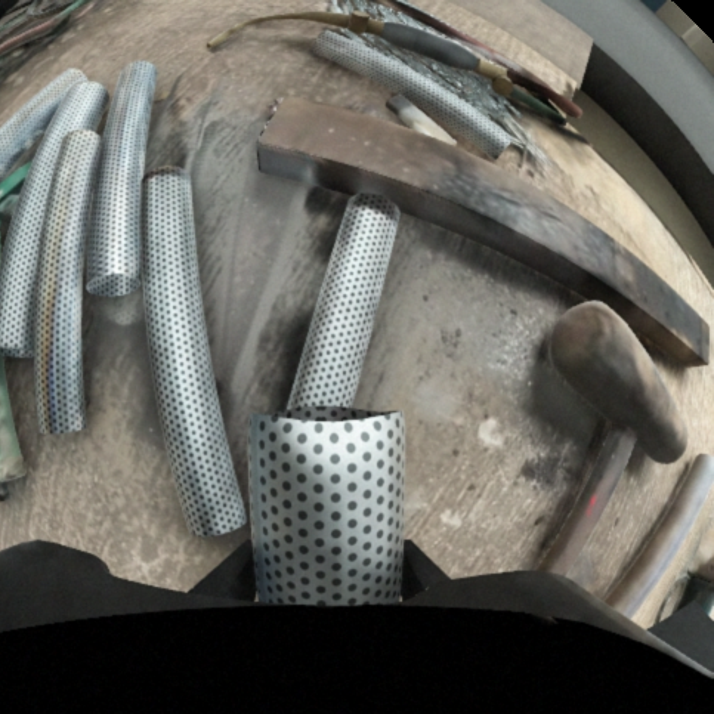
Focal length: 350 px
**Moving forward 12 cm along where it's aimed, does the hand stay short of the long rectangular bar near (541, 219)?
1: Yes
2: No**
1

**Moving forward 6.2 cm along where it's aimed, does the hand stay short of the wooden mallet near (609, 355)?
1: Yes
2: No**
1

**Moving forward 7 cm along where it's aimed, does the hand stay short of the perforated tube near (175, 277)?
1: No
2: Yes**
2

**What is the two-direction offset between the gripper axis and the long rectangular bar?
1: 17.9 cm left and 16.0 cm down
2: 17.9 cm left and 16.0 cm up
3: 17.9 cm right and 16.0 cm down
4: 17.9 cm right and 16.0 cm up**
4

